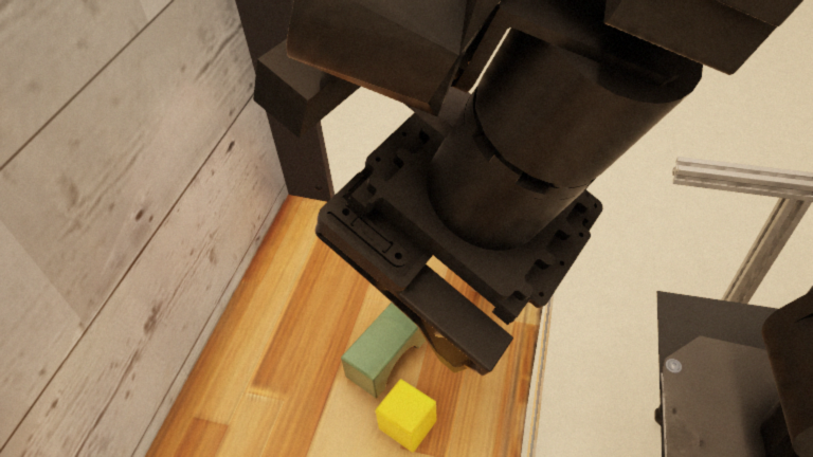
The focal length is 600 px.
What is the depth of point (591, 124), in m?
0.18
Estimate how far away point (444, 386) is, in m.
0.43
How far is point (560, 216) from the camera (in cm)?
27.6
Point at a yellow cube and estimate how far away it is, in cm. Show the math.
Location: (402, 416)
Edges: (390, 437), (422, 392)
Span in pixels = √((422 − 390)² + (437 − 392)²) = 55 px
Actual span ≈ 3.8 cm
Depth = focal length × actual span / span in pixels = 600 × 3.8 / 55 = 41.5 cm
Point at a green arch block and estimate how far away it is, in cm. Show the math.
Location: (376, 353)
Edges: (362, 333), (395, 363)
Span in pixels = √((395 − 362)² + (363 − 333)²) = 45 px
Actual span ≈ 3.2 cm
Depth = focal length × actual span / span in pixels = 600 × 3.2 / 45 = 42.7 cm
